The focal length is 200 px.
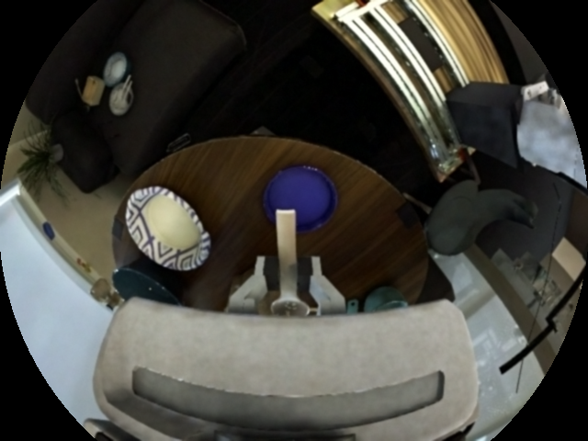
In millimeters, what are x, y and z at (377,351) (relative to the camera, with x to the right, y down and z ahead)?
(36, 57, 71)

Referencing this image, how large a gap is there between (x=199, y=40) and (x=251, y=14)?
557mm

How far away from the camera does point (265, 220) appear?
0.962ft

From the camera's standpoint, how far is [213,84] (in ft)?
3.313

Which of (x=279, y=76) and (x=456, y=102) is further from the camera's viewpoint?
(x=279, y=76)

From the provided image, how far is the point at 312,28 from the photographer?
0.842 metres

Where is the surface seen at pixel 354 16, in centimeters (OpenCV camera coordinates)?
(13.2, -44.6, 27.1)

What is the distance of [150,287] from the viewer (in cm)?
37.7

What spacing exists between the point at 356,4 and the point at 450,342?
57.4cm

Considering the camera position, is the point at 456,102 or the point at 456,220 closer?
the point at 456,102

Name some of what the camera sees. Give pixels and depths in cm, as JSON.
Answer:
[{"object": "purple lid", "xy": [302, 186], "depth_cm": 26.3}, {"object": "patterned bowl", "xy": [150, 208], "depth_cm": 27.3}, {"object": "chair", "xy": [458, 213], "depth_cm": 103.1}, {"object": "spoon", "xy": [290, 278], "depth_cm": 14.0}]

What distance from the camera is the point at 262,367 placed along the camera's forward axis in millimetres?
67

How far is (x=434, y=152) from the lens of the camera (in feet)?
1.506

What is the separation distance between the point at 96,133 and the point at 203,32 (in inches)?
32.18

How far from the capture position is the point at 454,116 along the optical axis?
367 mm

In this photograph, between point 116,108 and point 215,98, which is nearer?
point 116,108

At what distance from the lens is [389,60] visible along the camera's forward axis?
0.326 metres

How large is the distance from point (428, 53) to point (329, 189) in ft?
1.531
